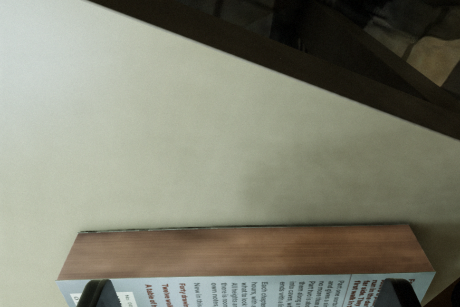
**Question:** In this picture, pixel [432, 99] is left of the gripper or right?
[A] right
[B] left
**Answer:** A

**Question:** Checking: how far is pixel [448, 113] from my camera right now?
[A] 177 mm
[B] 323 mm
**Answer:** A

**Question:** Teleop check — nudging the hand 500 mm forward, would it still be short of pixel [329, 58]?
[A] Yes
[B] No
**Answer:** B

